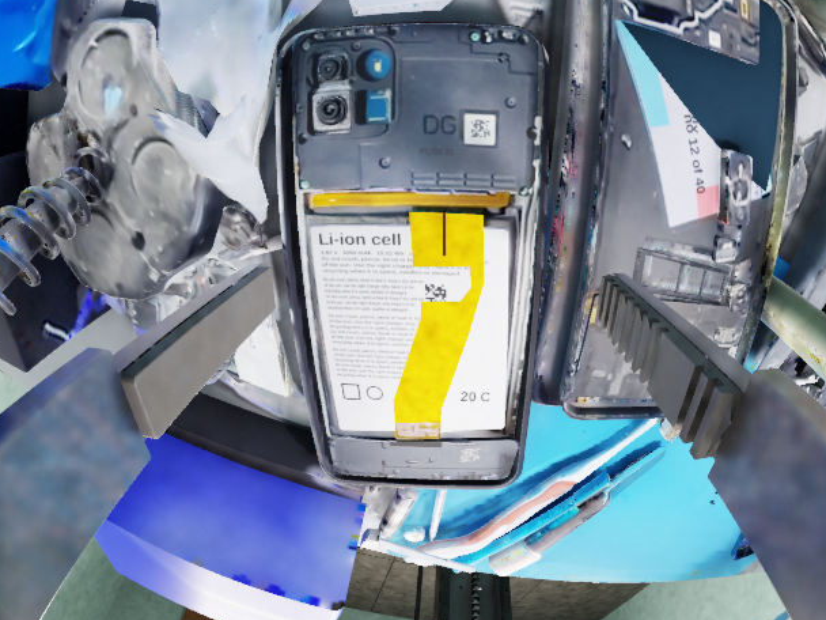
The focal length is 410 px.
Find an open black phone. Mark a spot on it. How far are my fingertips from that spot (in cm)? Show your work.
Where the fingertips would meet: pixel (435, 291), depth ~ 9.8 cm
Open black phone: pixel (431, 287), depth ~ 12.7 cm
Ahead = object depth - fingertip depth = 12.7 - 9.8 = 2.9 cm
Right of the fingertips ~ -0.2 cm
Down from the fingertips ~ -0.2 cm
Total distance = sqrt(ahead**2 + right**2 + down**2) = sqrt(2.9**2 + (-0.2)**2 + (-0.2)**2) = 2.9 cm
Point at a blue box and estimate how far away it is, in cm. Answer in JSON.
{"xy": [196, 521], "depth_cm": 12.8}
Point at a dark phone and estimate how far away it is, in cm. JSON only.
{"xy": [556, 316], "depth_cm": 13.2}
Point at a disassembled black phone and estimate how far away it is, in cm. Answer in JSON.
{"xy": [660, 165], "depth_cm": 10.9}
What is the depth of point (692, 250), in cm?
12.0
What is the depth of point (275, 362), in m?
0.160
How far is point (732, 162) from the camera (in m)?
0.101
